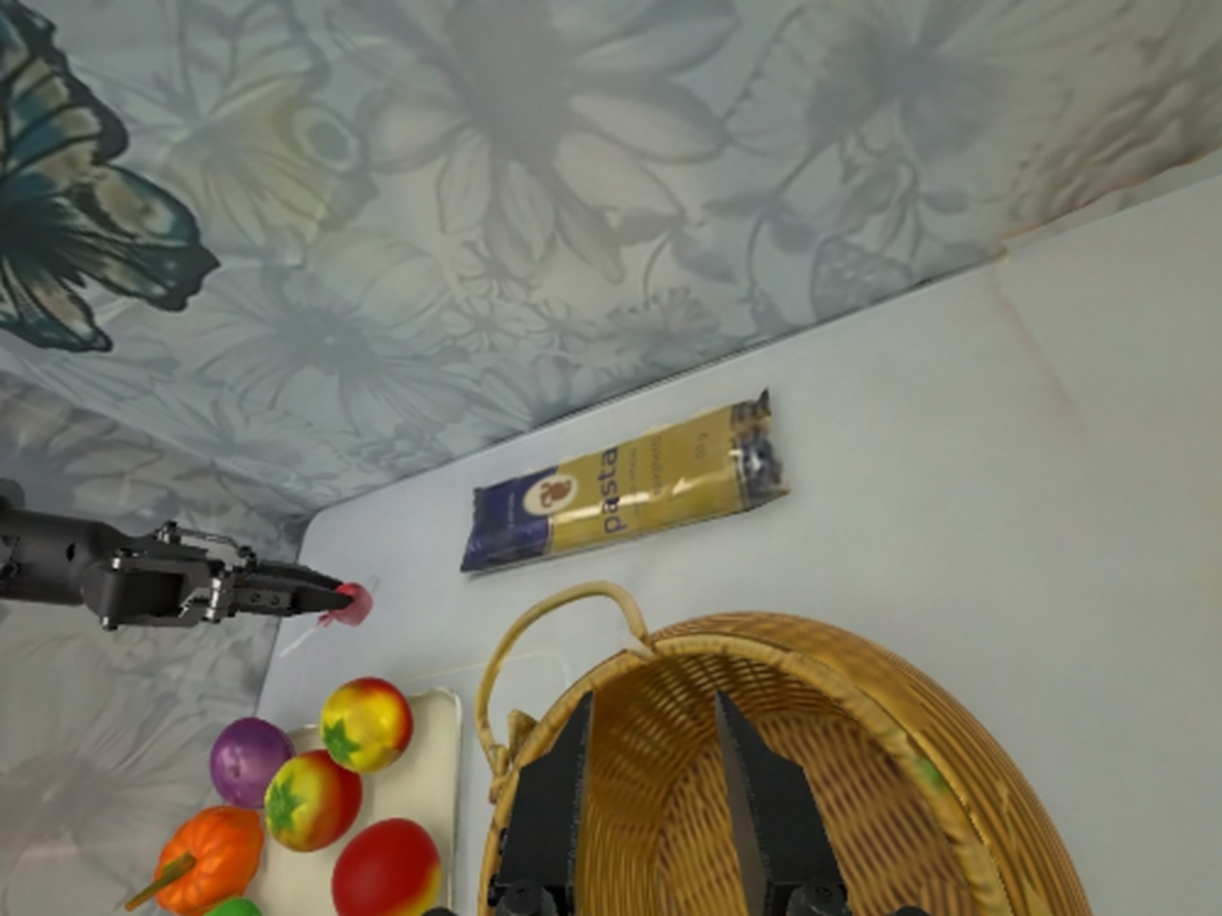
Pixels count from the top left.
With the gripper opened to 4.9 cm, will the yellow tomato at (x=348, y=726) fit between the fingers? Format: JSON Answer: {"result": false}
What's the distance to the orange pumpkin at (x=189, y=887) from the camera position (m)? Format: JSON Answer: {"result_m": 0.484}
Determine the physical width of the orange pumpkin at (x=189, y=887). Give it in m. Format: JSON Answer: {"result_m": 0.080}
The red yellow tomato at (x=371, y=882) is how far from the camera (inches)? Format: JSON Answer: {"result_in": 14.7}
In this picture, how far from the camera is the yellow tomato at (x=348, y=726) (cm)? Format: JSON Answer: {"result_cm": 44.7}
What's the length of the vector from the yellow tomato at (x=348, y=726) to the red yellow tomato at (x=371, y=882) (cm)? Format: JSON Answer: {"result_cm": 11.3}
